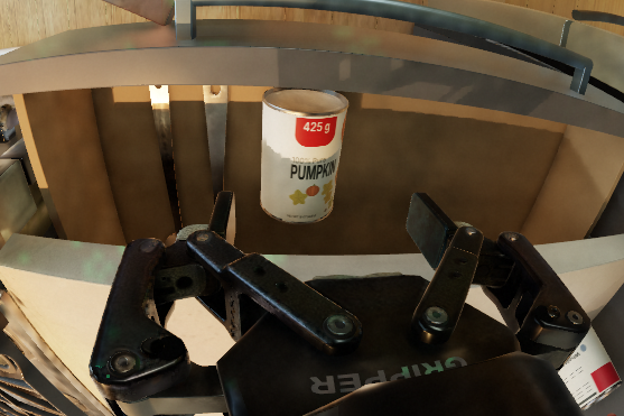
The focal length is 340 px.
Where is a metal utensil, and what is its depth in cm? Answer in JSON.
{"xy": [214, 132], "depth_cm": 33.6}
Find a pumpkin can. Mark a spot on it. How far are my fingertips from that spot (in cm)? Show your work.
Where the fingertips would meet: pixel (321, 197), depth ≈ 17.2 cm
Pumpkin can: pixel (310, 170), depth ≈ 28.4 cm
Ahead = object depth - fingertip depth = 28.4 - 17.2 = 11.2 cm
Right of the fingertips ≈ 0.5 cm
Down from the fingertips ≈ -1.7 cm
Distance = √(ahead² + right² + down²) = √(11.2² + 0.5² + (-1.7)²) = 11.3 cm
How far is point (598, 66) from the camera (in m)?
0.304
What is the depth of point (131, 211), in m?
0.398
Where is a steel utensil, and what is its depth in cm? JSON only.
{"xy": [164, 121], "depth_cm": 33.1}
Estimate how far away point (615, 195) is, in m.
0.278
